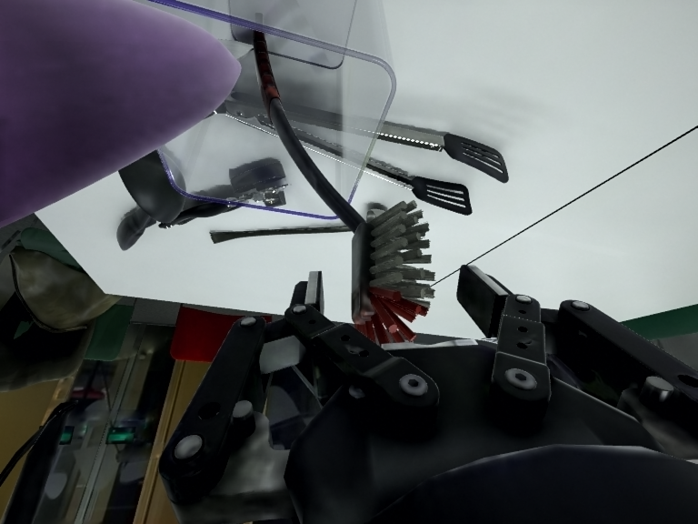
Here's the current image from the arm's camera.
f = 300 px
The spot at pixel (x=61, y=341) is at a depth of forty-nine inches.
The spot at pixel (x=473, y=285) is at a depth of six inches.
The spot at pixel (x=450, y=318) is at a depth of thirty-seven inches.
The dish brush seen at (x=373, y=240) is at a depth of seven inches.
